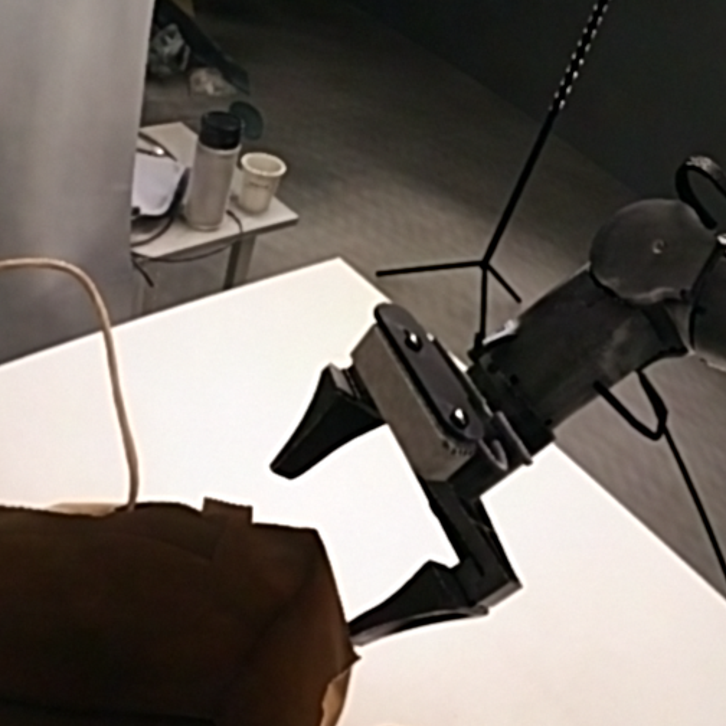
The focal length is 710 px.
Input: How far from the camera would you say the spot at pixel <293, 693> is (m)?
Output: about 0.303 meters
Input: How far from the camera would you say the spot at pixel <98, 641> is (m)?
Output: about 0.356 meters
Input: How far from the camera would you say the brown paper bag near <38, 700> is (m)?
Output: about 0.398 meters
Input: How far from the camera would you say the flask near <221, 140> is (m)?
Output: about 1.018 meters
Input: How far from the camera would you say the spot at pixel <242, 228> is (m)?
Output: about 1.143 meters
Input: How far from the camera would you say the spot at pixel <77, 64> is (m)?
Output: about 0.727 meters
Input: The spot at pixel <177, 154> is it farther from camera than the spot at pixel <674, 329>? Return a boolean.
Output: true
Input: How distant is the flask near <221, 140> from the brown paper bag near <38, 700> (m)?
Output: about 0.833 meters
